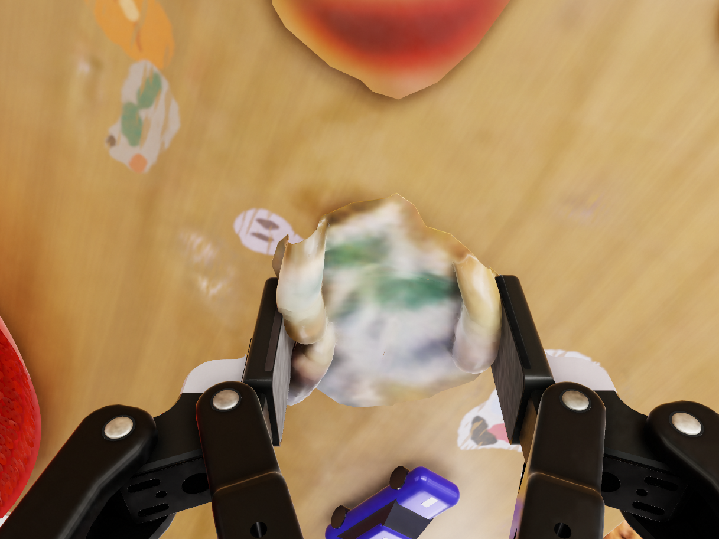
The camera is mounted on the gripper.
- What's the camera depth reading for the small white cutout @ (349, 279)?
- The distance between the lens and the small white cutout @ (349, 279) is 5.7 inches.
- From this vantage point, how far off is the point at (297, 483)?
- In this image, the depth of the point at (297, 483) is roughly 10.1 inches.
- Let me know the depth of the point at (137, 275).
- The depth of the point at (137, 275) is 7.4 inches.
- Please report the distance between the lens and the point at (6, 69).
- The picture puts the point at (6, 69) at a depth of 5.9 inches.
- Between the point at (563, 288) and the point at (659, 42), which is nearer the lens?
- Of the point at (659, 42) and the point at (563, 288), the shallower in depth is the point at (659, 42).
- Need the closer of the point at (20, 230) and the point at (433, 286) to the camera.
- Checking the point at (20, 230) against the point at (433, 286), the one with less depth is the point at (433, 286).
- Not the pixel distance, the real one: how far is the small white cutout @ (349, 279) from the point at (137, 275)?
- The distance separating the small white cutout @ (349, 279) and the point at (137, 275) is roughly 3.2 inches.
